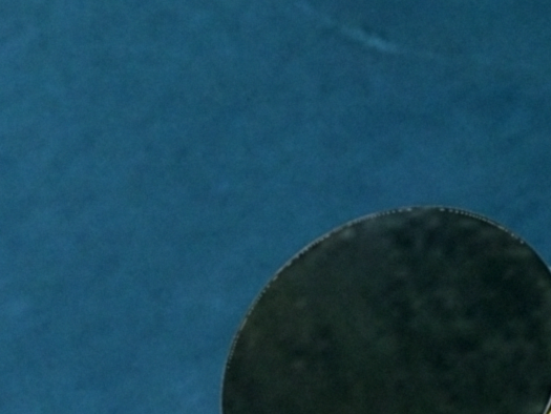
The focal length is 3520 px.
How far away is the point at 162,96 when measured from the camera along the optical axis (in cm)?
78.7

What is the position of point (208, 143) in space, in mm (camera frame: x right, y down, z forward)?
(-15, -14, 776)

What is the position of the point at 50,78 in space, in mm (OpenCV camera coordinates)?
(-51, -29, 801)

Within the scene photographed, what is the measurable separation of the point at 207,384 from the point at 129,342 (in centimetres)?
2.3

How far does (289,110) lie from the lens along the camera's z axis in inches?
30.42

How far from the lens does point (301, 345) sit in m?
0.622

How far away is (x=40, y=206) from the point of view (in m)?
0.783

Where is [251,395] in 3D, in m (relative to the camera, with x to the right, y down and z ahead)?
(-0.004, 0.033, 0.621)

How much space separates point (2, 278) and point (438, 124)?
0.337 ft

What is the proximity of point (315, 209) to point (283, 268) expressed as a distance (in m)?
0.126

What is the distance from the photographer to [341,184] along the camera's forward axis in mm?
758

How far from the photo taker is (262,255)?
2.479ft

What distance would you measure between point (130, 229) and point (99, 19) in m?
0.059

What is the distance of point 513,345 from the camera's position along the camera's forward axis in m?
0.605

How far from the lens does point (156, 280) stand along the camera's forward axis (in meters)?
0.762

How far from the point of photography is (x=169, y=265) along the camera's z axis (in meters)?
0.763
